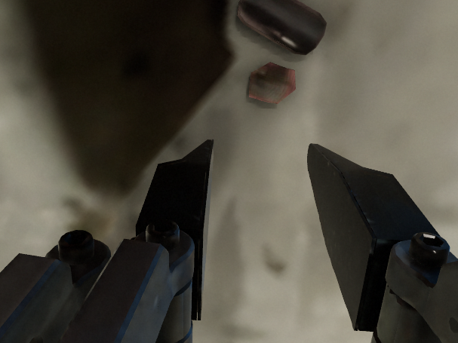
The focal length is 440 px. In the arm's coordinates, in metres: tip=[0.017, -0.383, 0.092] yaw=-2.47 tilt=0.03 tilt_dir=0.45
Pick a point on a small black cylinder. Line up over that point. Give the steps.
Small black cylinder: at (278, 22)
Spot straight below the gripper: (253, 82)
Error right in the image ≈ 0.008 m
Error up in the image ≈ 0.029 m
Image right, in the arm's axes = (cos(yaw), sin(yaw)) = (cos(-2.47), sin(-2.47)) = (-0.783, -0.622)
Image up, in the arm's axes = (-sin(yaw), cos(yaw)) = (0.622, -0.783)
Move = error right * image right + error up * image up = 0.008 * (-0.783, -0.622) + 0.029 * (0.622, -0.783) = (0.012, -0.028) m
Goal = tip + move = (0.017, -0.383) + (0.012, -0.028) = (0.029, -0.411) m
Distance to move = sqrt(0.012^2 + (-0.028)^2) = 0.030 m
Lined up to begin with (within 0.02 m)? 0.030 >= 0.02, so no
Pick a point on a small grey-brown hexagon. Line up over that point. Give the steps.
Small grey-brown hexagon: at (269, 89)
Spot straight below the gripper: (253, 82)
Error right in the image ≈ 0.007 m
Error up in the image ≈ -0.002 m
Image right, in the arm's axes = (cos(yaw), sin(yaw)) = (cos(-2.47), sin(-2.47)) = (-0.783, -0.622)
Image up, in the arm's axes = (-sin(yaw), cos(yaw)) = (0.622, -0.783)
Move = error right * image right + error up * image up = 0.007 * (-0.783, -0.622) + (-0.002) * (0.622, -0.783) = (-0.007, -0.003) m
Goal = tip + move = (0.017, -0.383) + (-0.007, -0.003) = (0.010, -0.386) m
Distance to move = sqrt((-0.007)^2 + (-0.003)^2) = 0.008 m
Lined up to begin with (within 0.02 m)? 0.008 < 0.02, so yes
